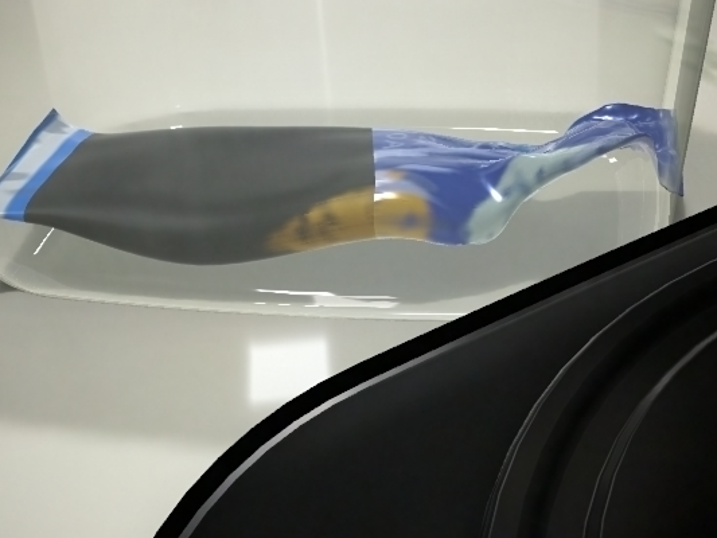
Under 80 millimetres from the camera, the surface at (218,350)?
no

Give the depth of the surface at (248,319) relative to the camera. I need it in millimetres. Tell me briefly.
The depth is 185 millimetres.

Based on this photo, what's the distance between the surface at (689,472) and the surface at (532,479)? I need it in millimetres. Tell me briefly.
That's roughly 11 millimetres.

I'd like to know which is nearer the camera: the surface at (576,440) or the surface at (73,308). Tell me briefly.
The surface at (576,440), by the look of it.

Give the 3D distance separating the surface at (248,319) and the surface at (437,379). I need it in millimetres. Tell me briefly.
I get 96 millimetres.

At what distance from the camera does the surface at (532,479) appear? I need it in millimetres. Tell me briefly.
The depth is 79 millimetres.

What is the distance between the camera and the surface at (689,472)? I need it in millimetres. Tell me briefly.
I'd estimate 80 millimetres.

Distance of the surface at (576,440) relative to the surface at (218,350)? I need it in millimetres. Tell me briefly.
They're about 101 millimetres apart.

